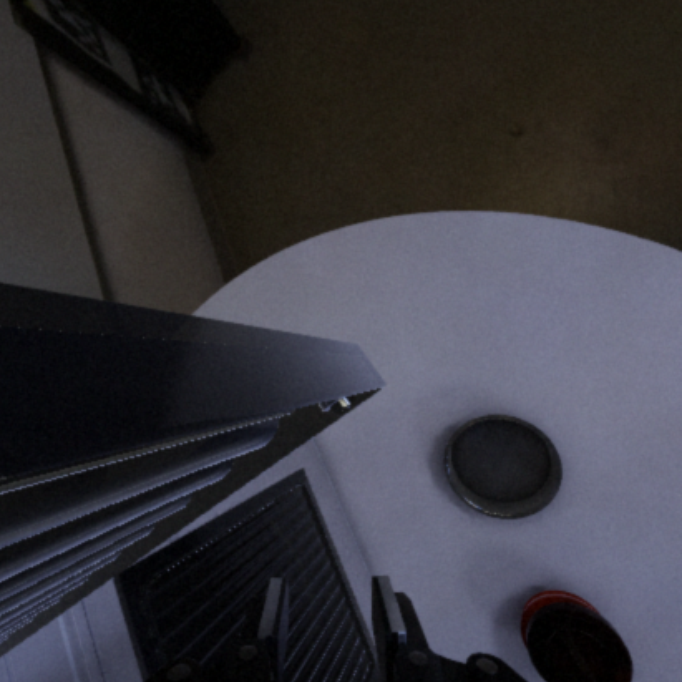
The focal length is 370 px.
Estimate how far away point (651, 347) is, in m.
0.298
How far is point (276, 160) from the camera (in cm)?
128.0
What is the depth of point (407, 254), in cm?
37.5
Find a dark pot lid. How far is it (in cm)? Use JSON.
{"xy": [574, 634], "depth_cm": 28.3}
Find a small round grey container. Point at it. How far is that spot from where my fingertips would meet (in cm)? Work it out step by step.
Where the fingertips would meet: pixel (331, 594), depth ≈ 15.0 cm
Small round grey container: pixel (521, 455), depth ≈ 32.7 cm
Forward = object depth - fingertip depth = 32.7 - 15.0 = 17.7 cm
Right of the fingertips ≈ 17.1 cm
Down from the fingertips ≈ -1.3 cm
Straight-line distance = √(forward² + right² + down²) = √(17.7² + 17.1² + (-1.3)²) = 24.6 cm
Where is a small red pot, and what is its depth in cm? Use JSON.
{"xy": [536, 603], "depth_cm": 30.2}
